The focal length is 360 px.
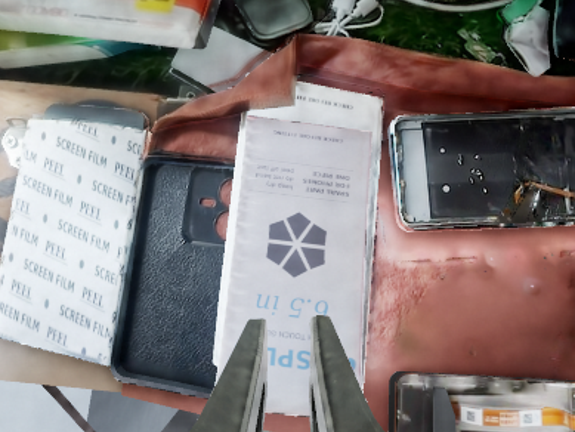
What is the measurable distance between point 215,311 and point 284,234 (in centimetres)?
7.9

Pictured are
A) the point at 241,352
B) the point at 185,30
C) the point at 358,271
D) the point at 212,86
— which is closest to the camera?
the point at 241,352

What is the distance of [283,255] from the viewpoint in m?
0.221

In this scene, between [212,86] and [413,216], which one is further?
[212,86]

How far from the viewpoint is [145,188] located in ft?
0.868

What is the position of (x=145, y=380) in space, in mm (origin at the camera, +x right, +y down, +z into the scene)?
(-92, 107, 243)

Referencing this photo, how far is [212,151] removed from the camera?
268 mm

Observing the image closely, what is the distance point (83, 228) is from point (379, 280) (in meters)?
0.207

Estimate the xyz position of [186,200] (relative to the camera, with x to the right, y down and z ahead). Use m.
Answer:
(-0.072, -0.012, 0.262)

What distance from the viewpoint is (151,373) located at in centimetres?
25.1

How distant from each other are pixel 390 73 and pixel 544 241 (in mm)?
165

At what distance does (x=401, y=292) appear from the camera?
251 millimetres

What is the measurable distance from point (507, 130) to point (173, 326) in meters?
0.278

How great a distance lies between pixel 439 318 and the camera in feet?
0.815

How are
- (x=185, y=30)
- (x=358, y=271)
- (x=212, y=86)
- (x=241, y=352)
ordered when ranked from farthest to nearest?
(x=212, y=86), (x=185, y=30), (x=358, y=271), (x=241, y=352)

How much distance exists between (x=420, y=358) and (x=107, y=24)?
0.311m

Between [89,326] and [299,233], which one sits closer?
[299,233]

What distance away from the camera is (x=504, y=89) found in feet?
0.846

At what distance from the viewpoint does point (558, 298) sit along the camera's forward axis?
0.246 meters

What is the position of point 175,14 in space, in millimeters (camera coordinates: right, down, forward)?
(-75, -136, 242)

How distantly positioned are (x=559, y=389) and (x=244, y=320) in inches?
8.40

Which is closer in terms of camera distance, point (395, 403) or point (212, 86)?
point (395, 403)

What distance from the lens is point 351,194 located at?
223mm
